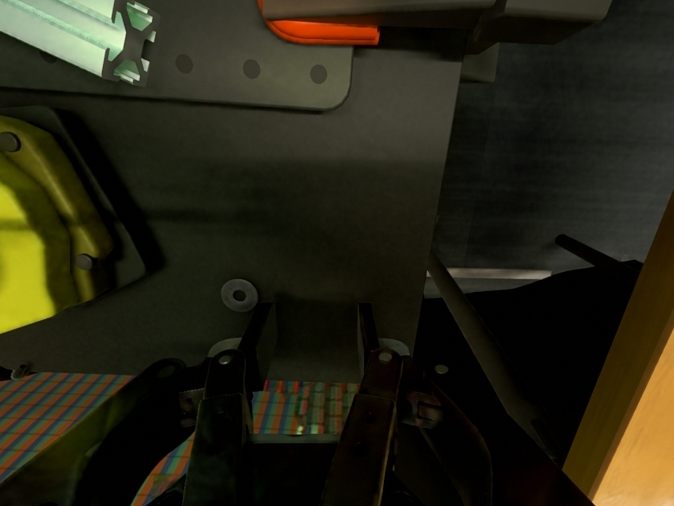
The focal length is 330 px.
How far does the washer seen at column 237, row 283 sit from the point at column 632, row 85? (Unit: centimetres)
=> 120 cm
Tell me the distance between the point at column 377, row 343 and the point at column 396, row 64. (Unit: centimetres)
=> 11 cm
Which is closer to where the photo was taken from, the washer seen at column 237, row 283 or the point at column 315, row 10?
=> the point at column 315, row 10
